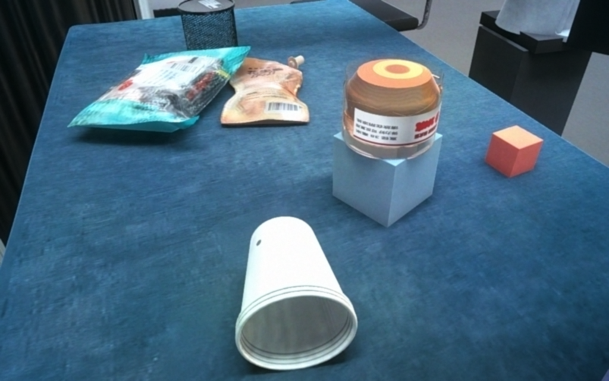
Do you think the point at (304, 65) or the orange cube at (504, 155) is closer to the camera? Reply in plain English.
It's the orange cube at (504, 155).

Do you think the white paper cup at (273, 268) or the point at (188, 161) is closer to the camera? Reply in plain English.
It's the white paper cup at (273, 268).

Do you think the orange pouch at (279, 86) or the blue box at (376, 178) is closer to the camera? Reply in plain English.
It's the blue box.

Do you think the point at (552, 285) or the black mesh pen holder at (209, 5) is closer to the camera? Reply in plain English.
It's the point at (552, 285).

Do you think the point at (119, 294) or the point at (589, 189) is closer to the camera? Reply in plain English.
It's the point at (119, 294).

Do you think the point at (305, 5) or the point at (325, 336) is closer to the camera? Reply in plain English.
It's the point at (325, 336).

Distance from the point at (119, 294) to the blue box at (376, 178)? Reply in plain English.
Approximately 23 cm.

